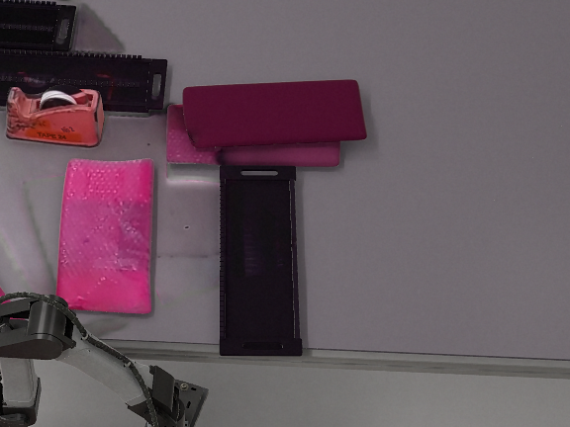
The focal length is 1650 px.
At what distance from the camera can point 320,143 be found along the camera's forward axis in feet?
11.172

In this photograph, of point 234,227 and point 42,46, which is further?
point 42,46

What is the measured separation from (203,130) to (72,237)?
0.368 meters

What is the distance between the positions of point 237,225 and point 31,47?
2.155 ft

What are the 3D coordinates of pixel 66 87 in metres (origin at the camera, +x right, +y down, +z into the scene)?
(-0.443, -0.256, 3.345)

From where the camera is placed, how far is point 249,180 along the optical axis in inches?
131.46

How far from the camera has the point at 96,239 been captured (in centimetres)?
321.9

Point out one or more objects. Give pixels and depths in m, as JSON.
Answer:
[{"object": "black rack", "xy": [252, 257], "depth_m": 3.223}, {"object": "red tape dispenser", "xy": [72, 125], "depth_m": 3.376}, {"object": "white tape roll", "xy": [60, 98], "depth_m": 3.347}]

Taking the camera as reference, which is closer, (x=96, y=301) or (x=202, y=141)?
(x=96, y=301)

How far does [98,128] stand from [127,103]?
0.334 ft

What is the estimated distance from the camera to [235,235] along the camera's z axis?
10.676 ft

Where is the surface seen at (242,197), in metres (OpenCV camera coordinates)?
(-0.084, -0.033, 3.315)

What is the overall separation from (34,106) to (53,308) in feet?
2.638

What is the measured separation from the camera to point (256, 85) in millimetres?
3469

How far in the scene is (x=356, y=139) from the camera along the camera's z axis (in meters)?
3.398

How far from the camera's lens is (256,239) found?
10.663 feet

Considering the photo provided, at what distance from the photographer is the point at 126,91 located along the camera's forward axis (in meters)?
3.488
